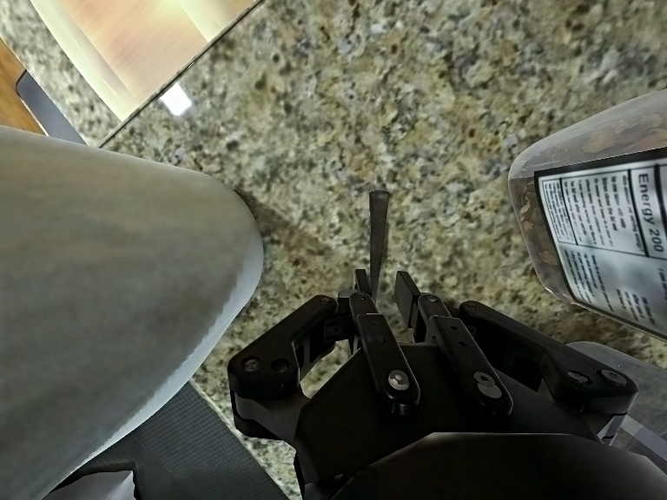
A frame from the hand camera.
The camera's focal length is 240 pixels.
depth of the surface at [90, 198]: 3.1 inches
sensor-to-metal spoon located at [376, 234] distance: 7.6 inches
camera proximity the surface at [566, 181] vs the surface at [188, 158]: the surface at [566, 181]
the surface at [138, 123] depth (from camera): 7.7 inches
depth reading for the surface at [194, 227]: 4.7 inches
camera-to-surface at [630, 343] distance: 8.0 inches
